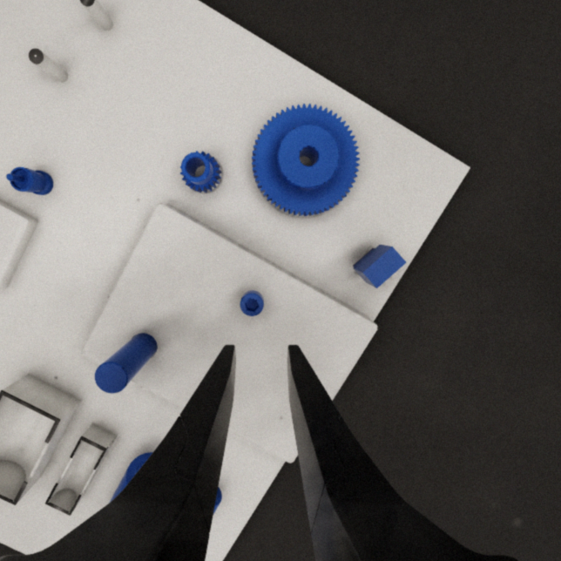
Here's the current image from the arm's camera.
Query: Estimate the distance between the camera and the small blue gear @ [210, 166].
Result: ~147 mm
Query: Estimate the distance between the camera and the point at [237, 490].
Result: ~208 mm
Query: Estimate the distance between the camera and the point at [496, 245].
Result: ~193 mm
